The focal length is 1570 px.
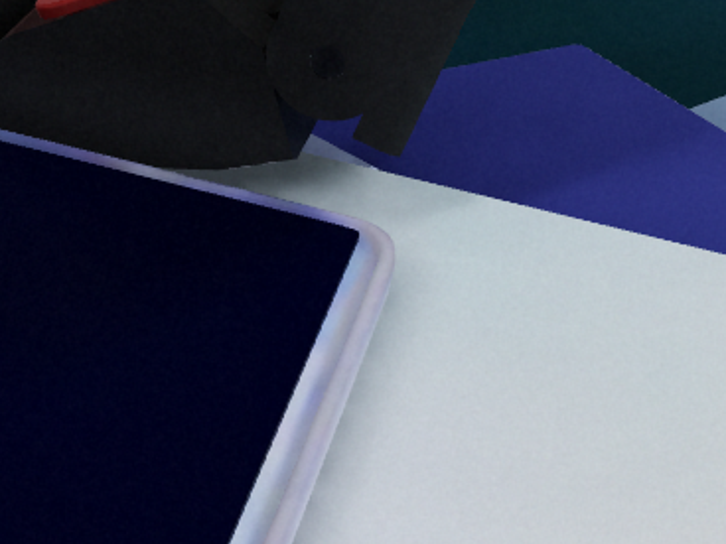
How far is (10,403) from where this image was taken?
217 mm

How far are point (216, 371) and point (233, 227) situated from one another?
0.123 feet

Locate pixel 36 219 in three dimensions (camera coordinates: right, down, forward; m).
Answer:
(-0.053, -0.008, 0.254)

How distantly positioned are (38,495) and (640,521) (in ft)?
0.28

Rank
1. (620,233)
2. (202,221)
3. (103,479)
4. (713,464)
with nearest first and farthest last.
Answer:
(103,479) → (713,464) → (202,221) → (620,233)

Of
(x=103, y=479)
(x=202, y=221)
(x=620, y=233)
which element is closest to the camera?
(x=103, y=479)

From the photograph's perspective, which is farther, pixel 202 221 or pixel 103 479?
pixel 202 221

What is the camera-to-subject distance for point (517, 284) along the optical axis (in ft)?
0.89

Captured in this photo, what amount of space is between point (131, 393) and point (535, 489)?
0.06 meters

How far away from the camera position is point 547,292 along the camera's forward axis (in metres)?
0.27

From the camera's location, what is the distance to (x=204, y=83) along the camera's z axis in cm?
27.0

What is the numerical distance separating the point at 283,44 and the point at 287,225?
0.03 meters

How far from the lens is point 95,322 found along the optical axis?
23.4 centimetres

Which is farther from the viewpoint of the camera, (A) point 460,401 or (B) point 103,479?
(A) point 460,401

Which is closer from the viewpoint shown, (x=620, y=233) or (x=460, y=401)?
(x=460, y=401)

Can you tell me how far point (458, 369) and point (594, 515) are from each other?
36 millimetres

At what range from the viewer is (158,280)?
0.24m

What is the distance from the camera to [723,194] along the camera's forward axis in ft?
1.01

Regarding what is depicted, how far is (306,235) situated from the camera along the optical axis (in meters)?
0.26

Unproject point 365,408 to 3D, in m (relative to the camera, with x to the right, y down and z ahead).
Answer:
(0.000, 0.021, 0.239)

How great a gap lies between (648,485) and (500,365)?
33mm

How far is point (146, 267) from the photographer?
0.812ft

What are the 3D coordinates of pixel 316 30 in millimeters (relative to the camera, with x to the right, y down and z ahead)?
(-8, -39, 259)
